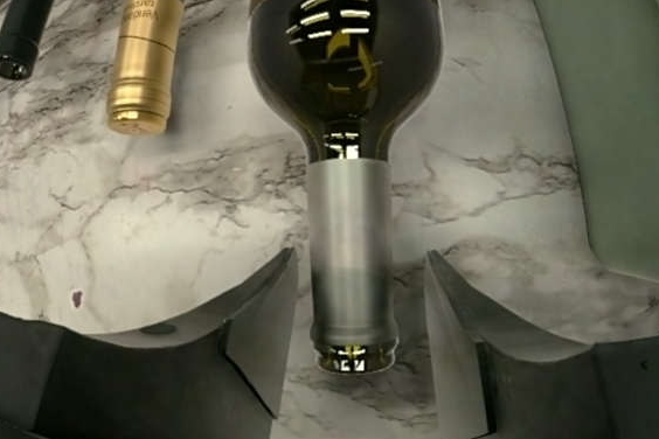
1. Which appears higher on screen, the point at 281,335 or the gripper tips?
the gripper tips
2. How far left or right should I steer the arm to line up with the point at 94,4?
left 0.184 metres
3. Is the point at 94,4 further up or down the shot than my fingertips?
up
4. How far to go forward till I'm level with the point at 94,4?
0.149 metres
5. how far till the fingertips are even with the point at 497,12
0.117 metres
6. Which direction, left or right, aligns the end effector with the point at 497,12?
right
